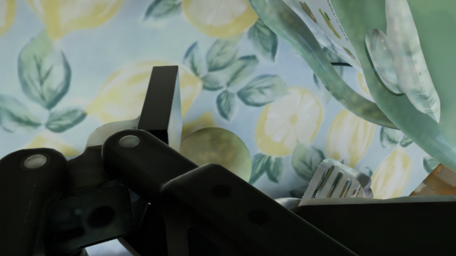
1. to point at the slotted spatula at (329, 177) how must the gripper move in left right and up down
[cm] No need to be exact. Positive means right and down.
(7, 25)
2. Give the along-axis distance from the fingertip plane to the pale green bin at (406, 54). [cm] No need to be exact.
7
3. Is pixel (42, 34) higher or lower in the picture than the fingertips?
higher
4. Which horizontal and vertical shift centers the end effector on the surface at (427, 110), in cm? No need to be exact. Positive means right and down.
(7, 6)
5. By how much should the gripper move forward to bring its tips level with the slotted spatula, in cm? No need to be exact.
28
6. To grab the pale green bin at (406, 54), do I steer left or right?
right
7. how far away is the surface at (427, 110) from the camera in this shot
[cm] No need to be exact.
27
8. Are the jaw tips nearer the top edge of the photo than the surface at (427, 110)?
yes
